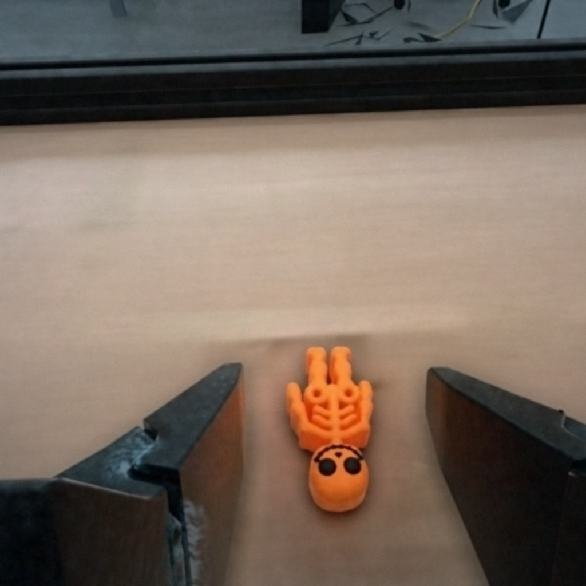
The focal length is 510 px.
how far is pixel (70, 261) in front of gripper along the direction its pointing
Reply in plain English. -> Ignoring sideways offset, pixel (70, 261) is ahead of the fingertips along the gripper's pointing direction by 5.3 cm.
how much the gripper must go left-right, up-down and front-back for touching pixel (0, 155)? Reply in plain English. -> To land the fingertips on pixel (0, 155), translate the gripper 11.7 cm to the left, 4.3 cm up and 10.3 cm forward.
Gripper needs to go left or right to reach pixel (70, 261)? Reply in plain English. -> Compared with the jaws, pixel (70, 261) is off to the left.
How far ahead, along the approach direction, is pixel (539, 78) from the gripper fingers? Reply in plain English. -> The along-axis distance from the fingertips to pixel (539, 78) works out to 12.6 cm.
Does pixel (539, 78) appear on the right-hand side relative to the gripper? -> yes
